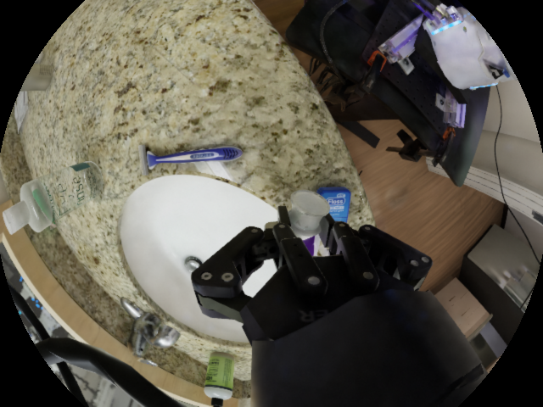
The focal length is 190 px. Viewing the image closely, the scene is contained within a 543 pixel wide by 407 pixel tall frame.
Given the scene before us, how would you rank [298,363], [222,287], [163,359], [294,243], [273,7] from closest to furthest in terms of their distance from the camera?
[298,363] < [222,287] < [294,243] < [163,359] < [273,7]

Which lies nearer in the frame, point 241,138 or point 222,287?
point 222,287

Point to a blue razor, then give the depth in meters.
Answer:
(221, 155), 0.189 meters

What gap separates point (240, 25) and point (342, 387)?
269 millimetres

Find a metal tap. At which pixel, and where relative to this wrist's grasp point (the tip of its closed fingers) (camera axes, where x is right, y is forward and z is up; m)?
[159,335], offset (-0.217, 0.056, -0.213)

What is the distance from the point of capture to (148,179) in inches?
8.11

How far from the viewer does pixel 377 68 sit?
0.230 meters

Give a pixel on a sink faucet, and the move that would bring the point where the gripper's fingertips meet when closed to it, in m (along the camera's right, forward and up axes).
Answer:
(137, 340), offset (-0.292, 0.069, -0.261)

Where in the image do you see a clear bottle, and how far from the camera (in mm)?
[62,193], 121 mm

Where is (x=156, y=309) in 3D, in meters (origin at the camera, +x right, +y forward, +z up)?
(-0.242, 0.306, -0.224)

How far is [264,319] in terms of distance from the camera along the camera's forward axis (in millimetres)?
60

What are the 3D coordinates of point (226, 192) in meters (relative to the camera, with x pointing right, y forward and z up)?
(-0.079, 0.324, 0.018)

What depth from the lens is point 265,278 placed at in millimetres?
429

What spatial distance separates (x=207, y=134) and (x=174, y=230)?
282mm

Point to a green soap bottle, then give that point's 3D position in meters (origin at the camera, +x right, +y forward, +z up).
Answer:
(224, 361), at (-0.113, 0.335, -0.380)

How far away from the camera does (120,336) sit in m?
0.254

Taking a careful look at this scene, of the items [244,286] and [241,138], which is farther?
[244,286]

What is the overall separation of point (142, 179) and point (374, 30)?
0.471 m

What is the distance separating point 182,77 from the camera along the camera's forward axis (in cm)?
16.5

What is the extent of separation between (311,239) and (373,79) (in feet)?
0.909

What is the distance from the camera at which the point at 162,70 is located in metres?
0.158

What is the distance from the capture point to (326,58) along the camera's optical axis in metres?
0.254
